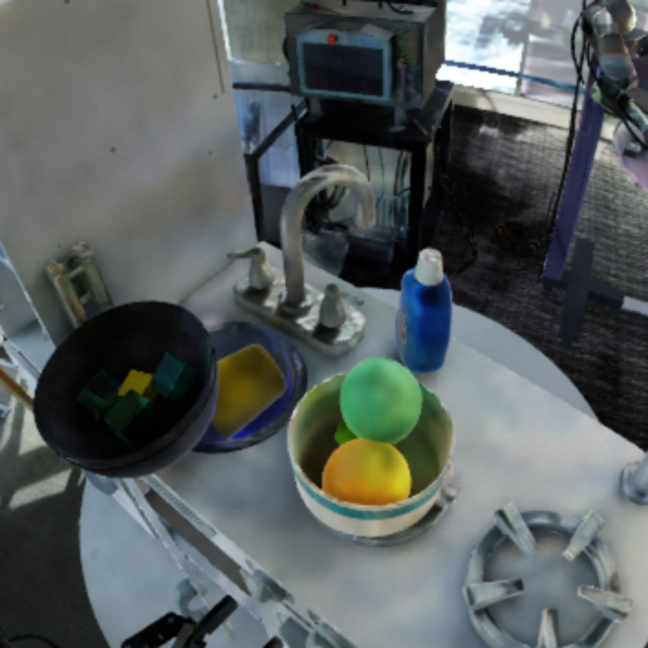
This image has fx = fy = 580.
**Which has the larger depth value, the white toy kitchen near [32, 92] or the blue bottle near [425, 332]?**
blue bottle

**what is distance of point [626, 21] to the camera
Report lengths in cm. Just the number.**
134.1

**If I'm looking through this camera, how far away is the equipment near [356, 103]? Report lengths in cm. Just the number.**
192.5

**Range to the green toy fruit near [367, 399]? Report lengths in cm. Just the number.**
39.8

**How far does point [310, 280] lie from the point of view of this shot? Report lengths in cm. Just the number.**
66.9

